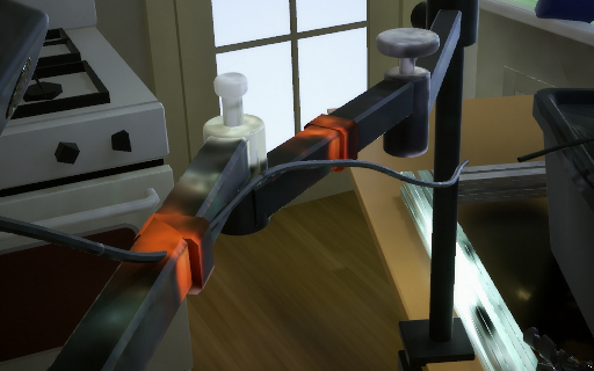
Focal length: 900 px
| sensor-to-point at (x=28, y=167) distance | 1.61 meters. |
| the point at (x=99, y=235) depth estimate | 1.71 meters. |
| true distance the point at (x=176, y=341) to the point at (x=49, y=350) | 0.26 meters. |
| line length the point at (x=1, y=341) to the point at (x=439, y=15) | 1.24 meters. |
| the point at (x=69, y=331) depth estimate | 1.76 meters. |
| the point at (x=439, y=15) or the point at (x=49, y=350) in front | The point at (x=439, y=15). |
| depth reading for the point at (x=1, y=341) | 1.71 meters. |
